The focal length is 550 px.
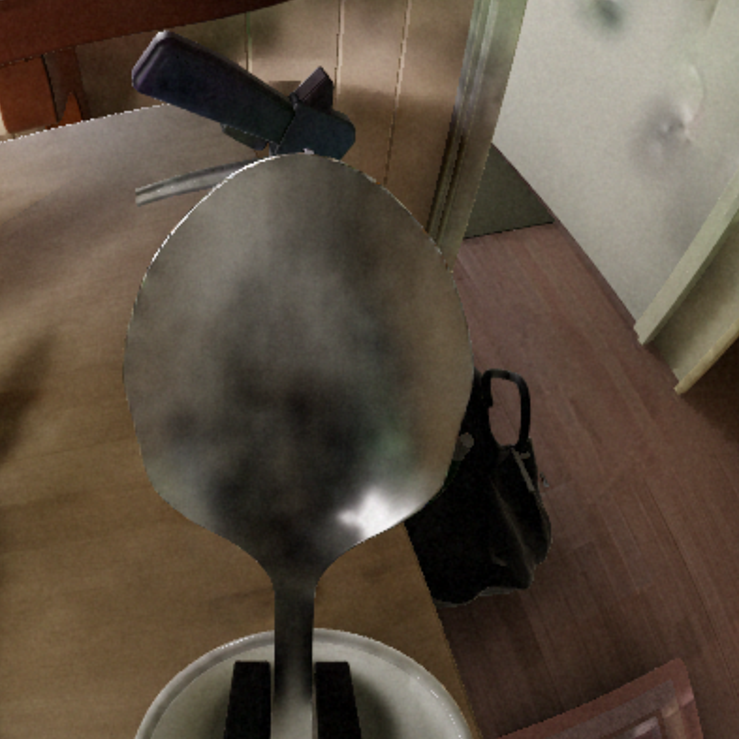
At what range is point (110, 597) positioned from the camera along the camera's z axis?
0.203 metres

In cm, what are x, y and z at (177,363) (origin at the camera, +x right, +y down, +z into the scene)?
(-2.3, 0.0, 6.3)

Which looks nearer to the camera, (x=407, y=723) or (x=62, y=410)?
(x=407, y=723)

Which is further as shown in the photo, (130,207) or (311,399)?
(130,207)

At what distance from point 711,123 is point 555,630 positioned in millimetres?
1238

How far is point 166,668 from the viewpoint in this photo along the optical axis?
19.2cm

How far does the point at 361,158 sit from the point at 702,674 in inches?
53.46

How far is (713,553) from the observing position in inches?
47.32

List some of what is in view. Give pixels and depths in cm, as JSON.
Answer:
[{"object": "metal spoon", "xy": [254, 424], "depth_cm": 7.6}]

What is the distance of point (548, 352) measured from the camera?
4.862 feet

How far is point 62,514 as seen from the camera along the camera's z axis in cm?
21.8

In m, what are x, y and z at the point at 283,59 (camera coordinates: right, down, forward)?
(-0.076, -0.298, 0.463)

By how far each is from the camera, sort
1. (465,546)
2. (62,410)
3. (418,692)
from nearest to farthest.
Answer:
(418,692) → (62,410) → (465,546)

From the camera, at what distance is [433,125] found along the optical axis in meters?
0.602

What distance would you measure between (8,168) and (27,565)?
31.3cm

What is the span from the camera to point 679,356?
57.53 inches

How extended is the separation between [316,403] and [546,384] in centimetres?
143.2

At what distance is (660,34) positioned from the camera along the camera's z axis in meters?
1.117
